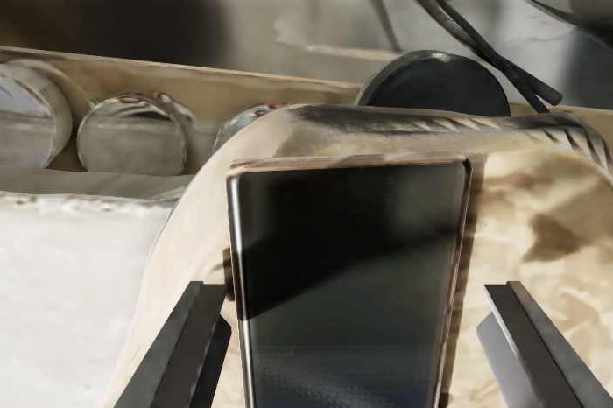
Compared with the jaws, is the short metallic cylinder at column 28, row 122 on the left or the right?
left
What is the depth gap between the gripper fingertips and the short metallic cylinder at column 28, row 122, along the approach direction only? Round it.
19 centimeters
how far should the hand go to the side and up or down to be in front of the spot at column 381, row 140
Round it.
right: 1 centimeter and up: 5 centimeters
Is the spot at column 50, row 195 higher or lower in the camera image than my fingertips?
higher
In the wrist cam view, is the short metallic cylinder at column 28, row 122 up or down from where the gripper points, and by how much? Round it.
up: 1 centimeter
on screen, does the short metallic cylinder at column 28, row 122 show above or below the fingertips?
above
